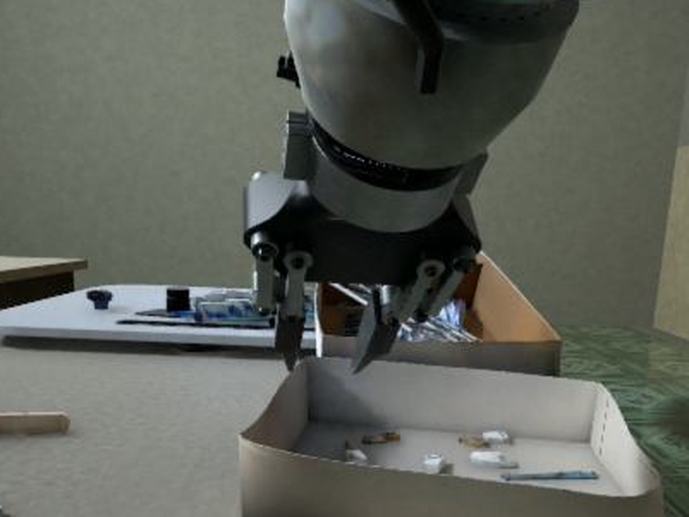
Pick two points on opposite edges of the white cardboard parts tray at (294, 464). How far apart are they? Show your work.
Real size ≈ 22.1 cm
Opposite edges: (239, 435), (659, 477)
Apparent size = √((659 - 239)² + (477 - 435)²) = 422 px
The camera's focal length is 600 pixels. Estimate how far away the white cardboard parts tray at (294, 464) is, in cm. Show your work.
Distance = focal length × real size / apparent size = 600 × 22.1 / 422 = 31.4 cm
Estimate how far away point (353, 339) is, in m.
0.464
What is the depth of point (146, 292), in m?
0.958
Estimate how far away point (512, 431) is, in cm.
45.3
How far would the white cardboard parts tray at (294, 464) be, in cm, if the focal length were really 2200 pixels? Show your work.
Distance = focal length × real size / apparent size = 2200 × 22.1 / 422 = 115.2 cm
